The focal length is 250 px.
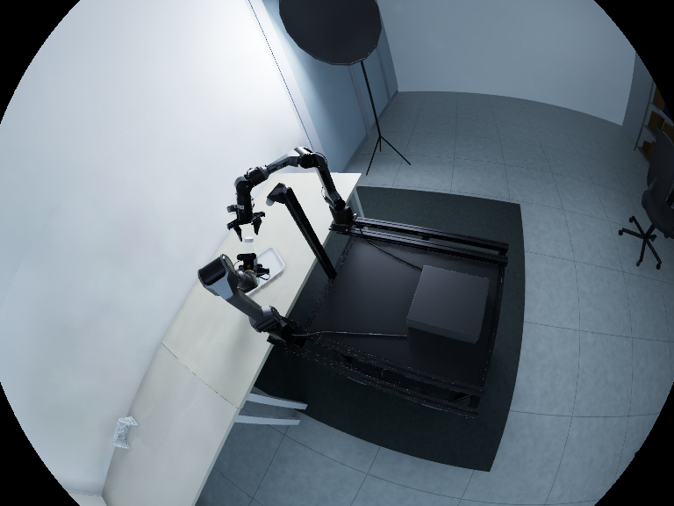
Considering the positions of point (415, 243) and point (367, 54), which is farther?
point (367, 54)

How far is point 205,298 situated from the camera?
1.215 m

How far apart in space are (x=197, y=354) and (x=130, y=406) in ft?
2.192

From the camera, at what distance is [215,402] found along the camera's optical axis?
0.832m

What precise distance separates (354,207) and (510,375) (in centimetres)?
149.5

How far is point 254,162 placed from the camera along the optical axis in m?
1.566

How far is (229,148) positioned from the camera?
4.461ft

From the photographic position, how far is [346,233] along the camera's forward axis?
3.962 feet

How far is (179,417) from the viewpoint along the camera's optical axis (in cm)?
81.1

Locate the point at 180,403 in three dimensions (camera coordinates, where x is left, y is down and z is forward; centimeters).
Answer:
(73.8, 70.9, 85.6)

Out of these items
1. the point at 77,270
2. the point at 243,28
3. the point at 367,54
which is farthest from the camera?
the point at 367,54

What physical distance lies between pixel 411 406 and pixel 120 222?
1852mm

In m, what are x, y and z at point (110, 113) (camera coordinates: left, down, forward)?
(1.033, -0.634, 0.663)

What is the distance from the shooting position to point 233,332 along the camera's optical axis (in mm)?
1034

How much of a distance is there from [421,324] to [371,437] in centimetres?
95.4

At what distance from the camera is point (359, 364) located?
3.638 feet

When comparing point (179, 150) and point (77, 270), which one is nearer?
point (77, 270)

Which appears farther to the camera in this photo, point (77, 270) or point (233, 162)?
point (233, 162)

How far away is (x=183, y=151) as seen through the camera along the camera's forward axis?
109.1cm

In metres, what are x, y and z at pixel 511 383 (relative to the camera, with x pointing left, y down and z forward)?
(-1.065, 0.796, 1.110)

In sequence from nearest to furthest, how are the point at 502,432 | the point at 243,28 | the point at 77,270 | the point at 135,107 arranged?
the point at 77,270
the point at 135,107
the point at 502,432
the point at 243,28

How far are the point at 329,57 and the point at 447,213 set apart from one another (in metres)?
1.695

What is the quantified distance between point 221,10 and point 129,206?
134.6cm
